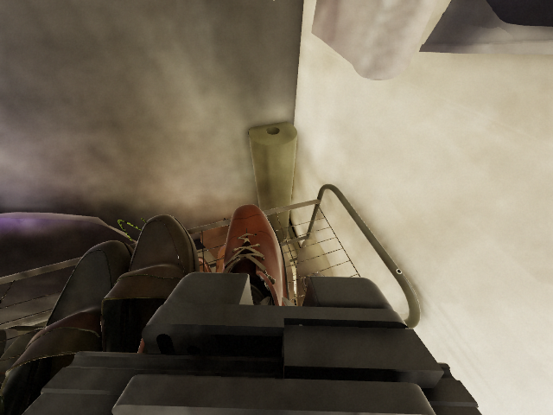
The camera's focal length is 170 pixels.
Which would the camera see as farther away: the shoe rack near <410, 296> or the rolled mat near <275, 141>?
rolled mat
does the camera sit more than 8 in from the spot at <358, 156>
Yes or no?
yes
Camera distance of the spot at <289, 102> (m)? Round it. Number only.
0.47
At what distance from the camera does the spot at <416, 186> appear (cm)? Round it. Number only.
20
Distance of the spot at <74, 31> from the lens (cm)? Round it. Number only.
27
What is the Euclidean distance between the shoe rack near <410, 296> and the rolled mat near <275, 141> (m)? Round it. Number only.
0.41
